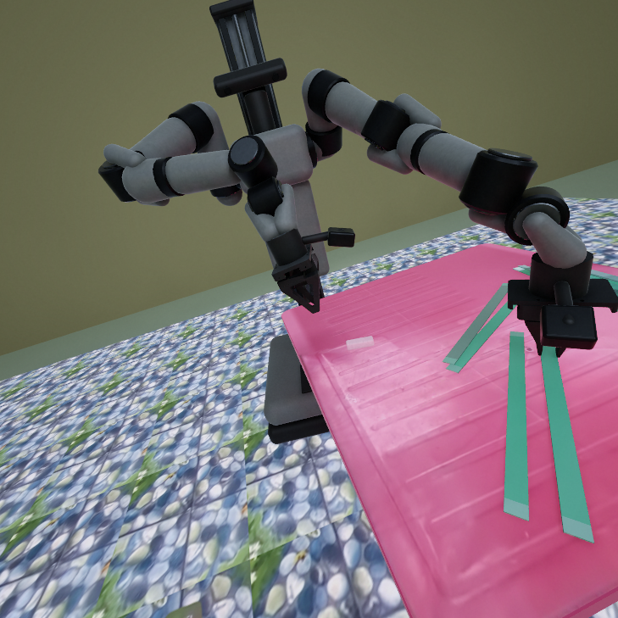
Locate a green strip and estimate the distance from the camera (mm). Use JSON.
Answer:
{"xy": [571, 476], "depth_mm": 271}

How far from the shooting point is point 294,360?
1.094 metres

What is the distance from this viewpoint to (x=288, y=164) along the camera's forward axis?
0.730m

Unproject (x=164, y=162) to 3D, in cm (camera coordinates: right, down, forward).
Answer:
(-24.2, -24.5, 48.2)

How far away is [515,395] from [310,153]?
0.681 meters

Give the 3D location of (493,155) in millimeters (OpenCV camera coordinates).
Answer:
(203, -168, 316)

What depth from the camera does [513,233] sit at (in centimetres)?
34.0

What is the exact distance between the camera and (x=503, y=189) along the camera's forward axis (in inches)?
12.57

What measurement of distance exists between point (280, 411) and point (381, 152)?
75.0cm

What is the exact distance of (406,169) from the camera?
0.513 meters

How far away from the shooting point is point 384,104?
0.501 meters

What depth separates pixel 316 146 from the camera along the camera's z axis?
2.455ft

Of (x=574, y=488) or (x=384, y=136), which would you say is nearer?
(x=574, y=488)

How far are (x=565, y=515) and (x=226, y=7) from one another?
1.097 m

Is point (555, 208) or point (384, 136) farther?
point (384, 136)

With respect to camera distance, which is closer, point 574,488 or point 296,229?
point 574,488

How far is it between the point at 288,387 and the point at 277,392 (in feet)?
0.127

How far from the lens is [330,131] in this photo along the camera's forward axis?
721mm
